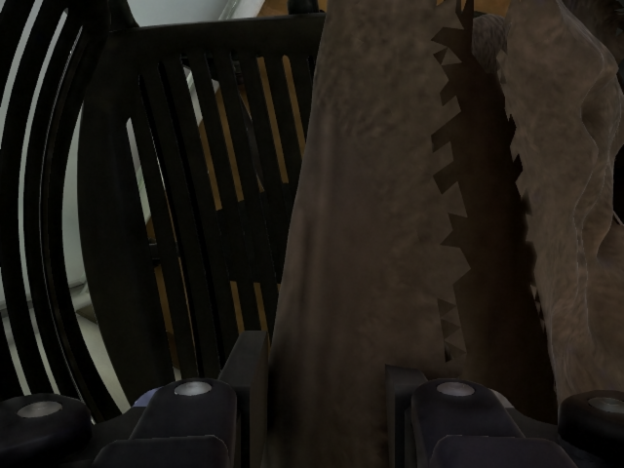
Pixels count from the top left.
Report the depth value at the black chair seen at (x=151, y=77).
51.7 cm
Tell me which of the surface at (x=230, y=408) and the surface at (x=462, y=150) is more distant from the lens.
The surface at (x=462, y=150)
what is distance of the surface at (x=499, y=212) to the camera
13.0 cm
Which is at less depth: the surface at (x=171, y=247) or the surface at (x=20, y=353)?
The surface at (x=20, y=353)
Is the surface at (x=613, y=290) further back in the scene than the surface at (x=53, y=98)? True or false?
False
Work out how far the surface at (x=53, y=98) is from the black chair seen at (x=151, y=77).
16.2 cm
